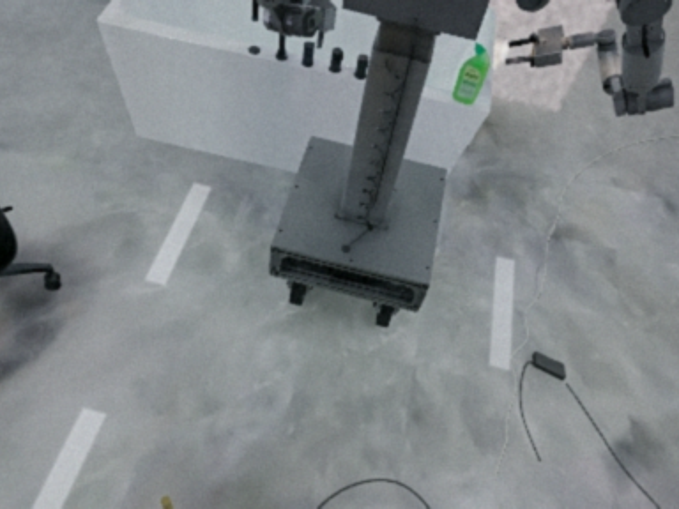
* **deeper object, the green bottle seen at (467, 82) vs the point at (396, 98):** green bottle seen at (467, 82)
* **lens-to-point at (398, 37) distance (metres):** 1.5
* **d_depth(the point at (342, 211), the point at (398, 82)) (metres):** 0.4
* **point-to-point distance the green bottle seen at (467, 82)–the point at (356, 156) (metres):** 0.6
